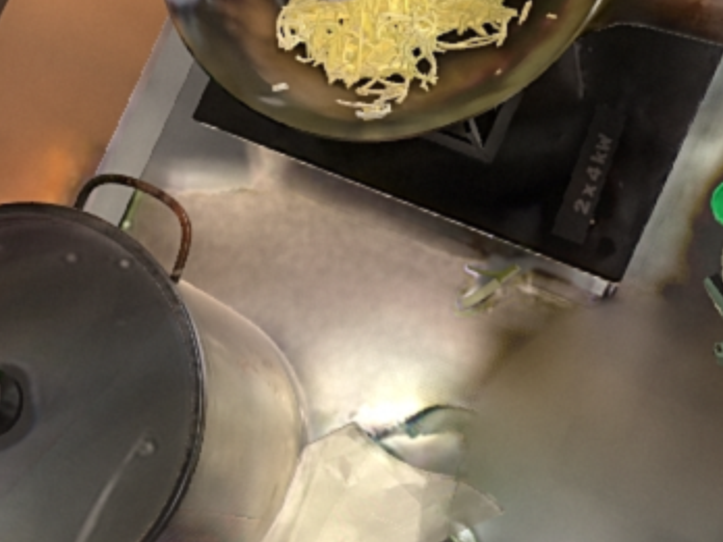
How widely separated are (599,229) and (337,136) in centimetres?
25.0

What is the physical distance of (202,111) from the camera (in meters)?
1.318

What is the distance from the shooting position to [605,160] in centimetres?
121.5

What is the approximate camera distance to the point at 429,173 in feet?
4.104

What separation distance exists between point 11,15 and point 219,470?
0.682 metres

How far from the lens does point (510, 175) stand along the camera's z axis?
1.232m

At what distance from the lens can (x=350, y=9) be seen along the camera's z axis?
3.966 ft

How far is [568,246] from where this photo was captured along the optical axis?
3.960 feet

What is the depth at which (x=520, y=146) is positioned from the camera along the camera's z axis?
1236 mm

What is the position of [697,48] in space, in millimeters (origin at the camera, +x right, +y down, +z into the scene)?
(275, -182, 1216)

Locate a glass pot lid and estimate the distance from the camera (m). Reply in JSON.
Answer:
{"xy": [59, 466], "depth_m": 1.009}

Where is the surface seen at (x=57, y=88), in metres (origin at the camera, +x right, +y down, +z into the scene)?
(-0.322, -0.193, 1.518)

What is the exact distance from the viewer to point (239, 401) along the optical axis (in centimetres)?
112.4
